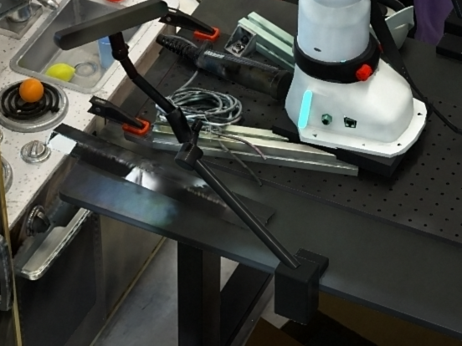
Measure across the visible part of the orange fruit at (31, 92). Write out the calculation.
Actual span ≈ 4.3 cm
Endpoints: (31, 78), (31, 102)
Apparent span = 102 − 78 = 24 px
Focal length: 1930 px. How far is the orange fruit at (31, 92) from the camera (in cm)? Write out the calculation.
Depth = focal length × actual span ÷ apparent span = 1930 × 4.3 ÷ 24 = 345.8 cm
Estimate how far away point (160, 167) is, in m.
3.08
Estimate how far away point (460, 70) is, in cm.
325.0
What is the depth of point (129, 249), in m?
3.75
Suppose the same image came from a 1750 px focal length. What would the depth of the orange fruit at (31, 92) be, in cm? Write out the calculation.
Depth = focal length × actual span ÷ apparent span = 1750 × 4.3 ÷ 24 = 313.5 cm
